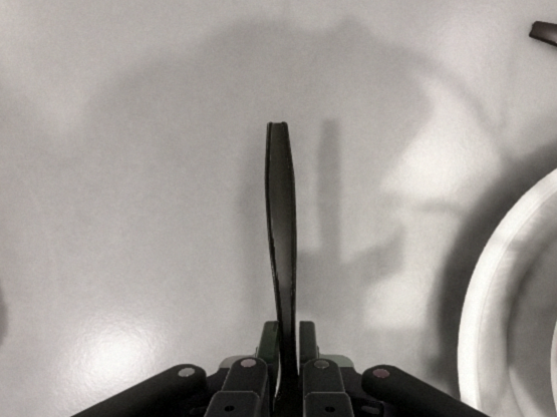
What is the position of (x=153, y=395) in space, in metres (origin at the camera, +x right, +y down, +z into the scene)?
(-0.035, 0.052, 0.107)

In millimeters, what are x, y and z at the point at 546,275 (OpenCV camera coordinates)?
(148, 37, 202)

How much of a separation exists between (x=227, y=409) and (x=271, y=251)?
8.0 centimetres

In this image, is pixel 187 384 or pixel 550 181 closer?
pixel 187 384

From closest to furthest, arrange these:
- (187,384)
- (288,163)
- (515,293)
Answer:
(187,384) < (288,163) < (515,293)

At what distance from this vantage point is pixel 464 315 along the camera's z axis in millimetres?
180

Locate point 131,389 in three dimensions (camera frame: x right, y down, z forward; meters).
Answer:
(-0.042, 0.052, 0.110)

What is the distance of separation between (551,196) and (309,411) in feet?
0.547

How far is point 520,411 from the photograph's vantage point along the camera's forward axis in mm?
195

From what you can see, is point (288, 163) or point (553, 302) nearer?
point (288, 163)

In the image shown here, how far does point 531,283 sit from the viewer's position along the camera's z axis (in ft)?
0.662

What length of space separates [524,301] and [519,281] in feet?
0.041

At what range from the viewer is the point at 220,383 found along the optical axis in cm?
12.1

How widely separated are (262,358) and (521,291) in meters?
0.155

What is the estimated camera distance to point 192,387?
0.371ft

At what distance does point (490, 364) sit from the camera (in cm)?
18.2

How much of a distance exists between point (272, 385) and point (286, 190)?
0.079 metres

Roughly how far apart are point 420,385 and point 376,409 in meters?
0.015

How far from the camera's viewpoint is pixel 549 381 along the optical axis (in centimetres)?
19.7

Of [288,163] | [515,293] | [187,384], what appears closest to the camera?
[187,384]

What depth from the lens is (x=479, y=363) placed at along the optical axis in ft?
0.587

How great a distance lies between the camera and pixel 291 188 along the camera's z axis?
169 mm
